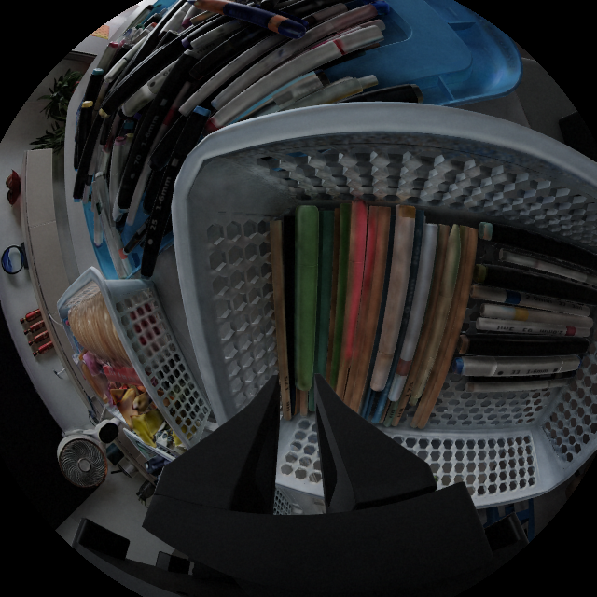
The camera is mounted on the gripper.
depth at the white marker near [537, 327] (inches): 4.2
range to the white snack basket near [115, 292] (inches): 6.7
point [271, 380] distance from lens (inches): 3.9
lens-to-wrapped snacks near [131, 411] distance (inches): 7.3
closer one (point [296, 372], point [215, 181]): point [215, 181]
